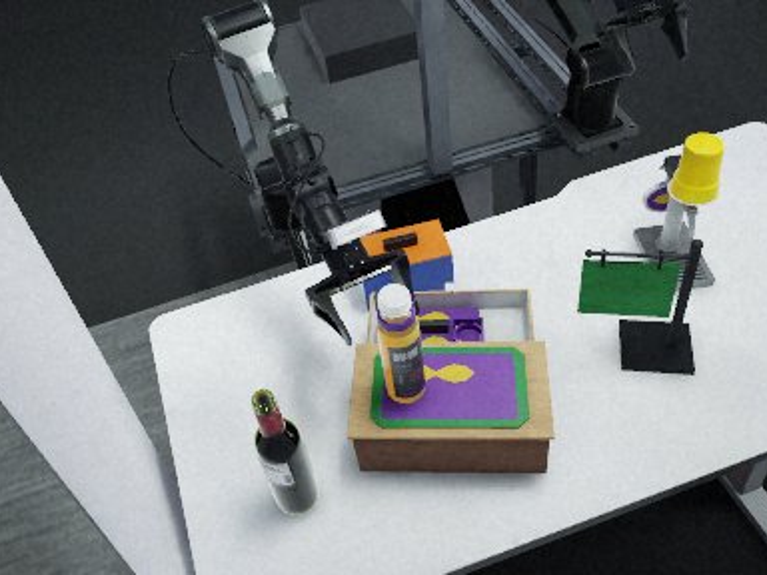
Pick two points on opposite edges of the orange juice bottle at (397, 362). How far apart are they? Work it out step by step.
Actual size: about 5.3 cm
Opposite edges: (381, 364), (423, 360)
Size in pixels = sqrt((423 - 381)^2 + (364 - 360)^2) = 42 px
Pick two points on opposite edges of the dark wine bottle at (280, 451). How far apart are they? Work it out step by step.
Actual size: about 6.0 cm
Opposite edges: (258, 459), (305, 443)
Size in pixels = sqrt((305 - 258)^2 + (459 - 443)^2) = 50 px
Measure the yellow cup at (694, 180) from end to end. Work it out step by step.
Actual size: about 10.0 cm
Opposite edges: (692, 205), (698, 134)
Size in pixels = sqrt((698 - 692)^2 + (205 - 134)^2) = 71 px
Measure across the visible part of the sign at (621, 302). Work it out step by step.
Actual size: about 14.4 cm
Opposite edges: (579, 300), (687, 307)
Size in pixels = sqrt((687 - 579)^2 + (307 - 300)^2) = 108 px
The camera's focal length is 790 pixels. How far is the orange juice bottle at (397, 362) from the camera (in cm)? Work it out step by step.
Distance from the camera = focal length * actual size / size in pixels = 790 * 5.3 / 42 = 99.7 cm
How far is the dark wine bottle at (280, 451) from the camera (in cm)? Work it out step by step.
Distance from the camera = focal length * actual size / size in pixels = 790 * 6.0 / 50 = 94.8 cm
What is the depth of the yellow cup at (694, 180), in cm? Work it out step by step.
Distance from the camera = focal length * actual size / size in pixels = 790 * 10.0 / 71 = 111.3 cm
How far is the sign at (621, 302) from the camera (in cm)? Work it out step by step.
Distance from the camera = focal length * actual size / size in pixels = 790 * 14.4 / 108 = 105.3 cm
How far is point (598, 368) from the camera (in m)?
1.17
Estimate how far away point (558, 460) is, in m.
1.08
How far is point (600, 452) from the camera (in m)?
1.08
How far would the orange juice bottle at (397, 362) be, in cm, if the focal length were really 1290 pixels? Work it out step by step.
Distance from the camera = focal length * actual size / size in pixels = 1290 * 5.3 / 42 = 162.8 cm
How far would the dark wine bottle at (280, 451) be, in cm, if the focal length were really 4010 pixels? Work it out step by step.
Distance from the camera = focal length * actual size / size in pixels = 4010 * 6.0 / 50 = 481.2 cm
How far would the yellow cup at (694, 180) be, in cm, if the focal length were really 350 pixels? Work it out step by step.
Distance from the camera = focal length * actual size / size in pixels = 350 * 10.0 / 71 = 49.3 cm
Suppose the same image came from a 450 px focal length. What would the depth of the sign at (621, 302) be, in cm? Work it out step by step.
Distance from the camera = focal length * actual size / size in pixels = 450 * 14.4 / 108 = 60.0 cm
